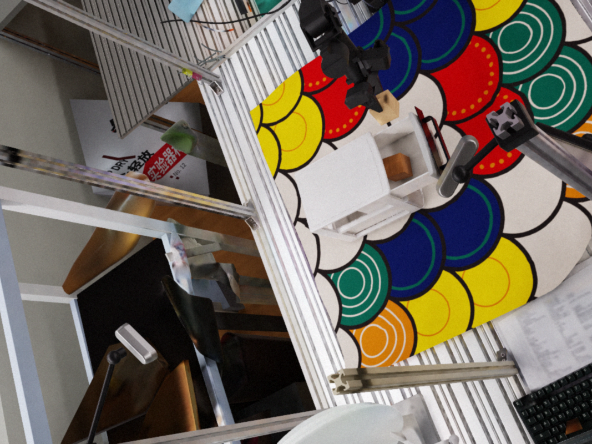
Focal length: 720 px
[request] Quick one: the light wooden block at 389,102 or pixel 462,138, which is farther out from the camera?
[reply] the light wooden block at 389,102
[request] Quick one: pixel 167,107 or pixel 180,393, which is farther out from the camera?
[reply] pixel 167,107
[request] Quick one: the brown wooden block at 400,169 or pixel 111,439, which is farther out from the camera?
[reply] pixel 111,439
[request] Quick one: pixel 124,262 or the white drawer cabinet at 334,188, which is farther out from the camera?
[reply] pixel 124,262
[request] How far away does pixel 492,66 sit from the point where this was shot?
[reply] 1.79 m
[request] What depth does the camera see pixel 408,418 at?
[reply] 1.72 m
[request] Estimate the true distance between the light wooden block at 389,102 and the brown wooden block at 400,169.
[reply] 0.17 m
